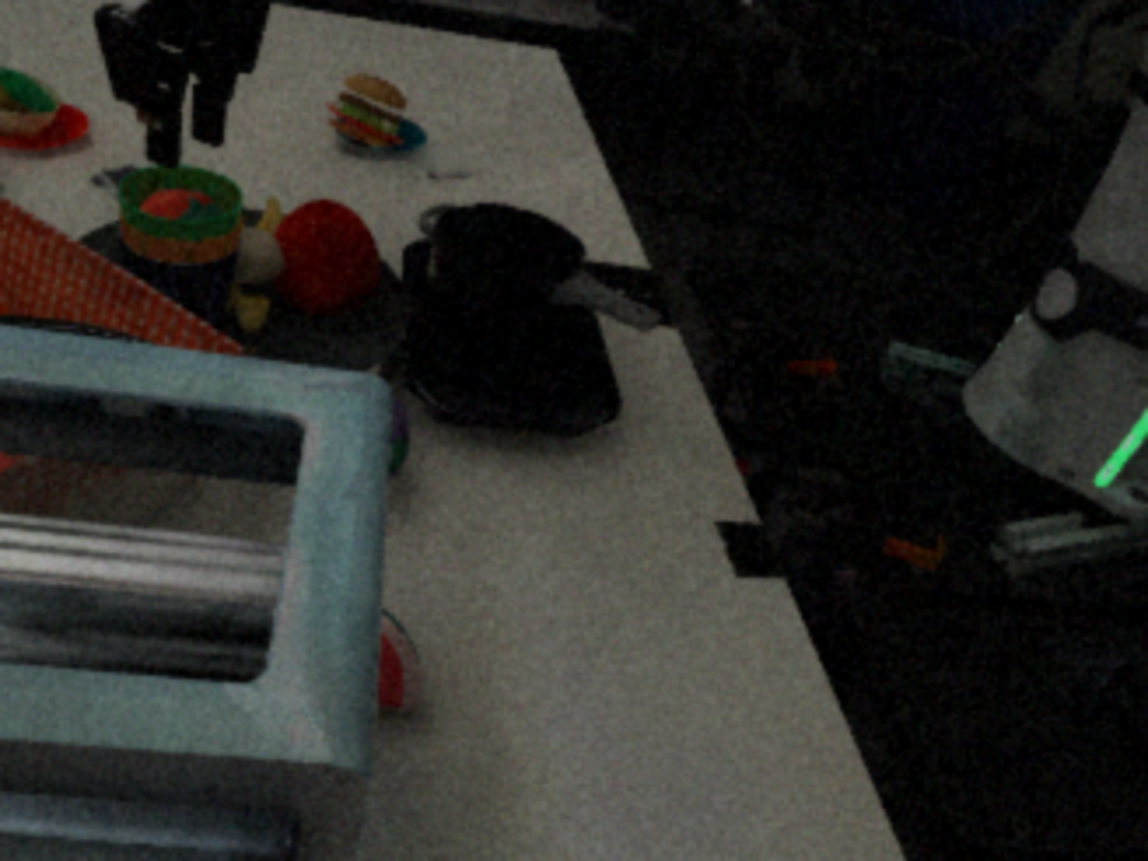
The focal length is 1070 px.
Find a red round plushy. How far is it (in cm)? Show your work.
Pixel: (316, 271)
Opposite edges: (327, 200), (327, 314)
Size in pixels = 314 - 200 = 114 px
Physical size ≈ 8.4 cm
Distance = focal length * physical size / size in pixels = 1070 * 8.4 / 114 = 78.8 cm
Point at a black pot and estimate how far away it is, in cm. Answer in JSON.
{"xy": [481, 299], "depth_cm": 77.3}
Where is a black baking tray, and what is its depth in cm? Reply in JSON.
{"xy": [537, 390], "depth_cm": 78.9}
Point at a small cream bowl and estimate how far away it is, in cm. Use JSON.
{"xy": [12, 124], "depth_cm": 93.7}
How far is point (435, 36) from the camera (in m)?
1.436
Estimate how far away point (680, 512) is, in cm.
71.4
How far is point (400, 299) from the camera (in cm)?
80.3
